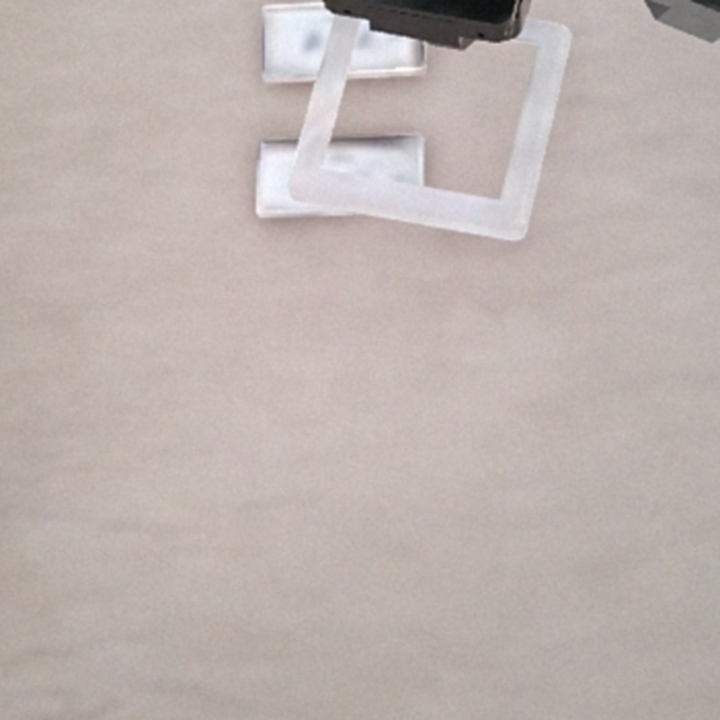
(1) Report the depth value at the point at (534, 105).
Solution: 101.6 cm
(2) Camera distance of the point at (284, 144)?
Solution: 109.2 cm
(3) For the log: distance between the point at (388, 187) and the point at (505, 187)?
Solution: 4.1 cm
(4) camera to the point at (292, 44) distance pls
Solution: 110.8 cm
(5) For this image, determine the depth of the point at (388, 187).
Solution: 100.7 cm
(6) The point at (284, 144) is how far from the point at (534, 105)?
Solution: 11.9 cm
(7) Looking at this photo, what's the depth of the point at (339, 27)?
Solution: 103.5 cm
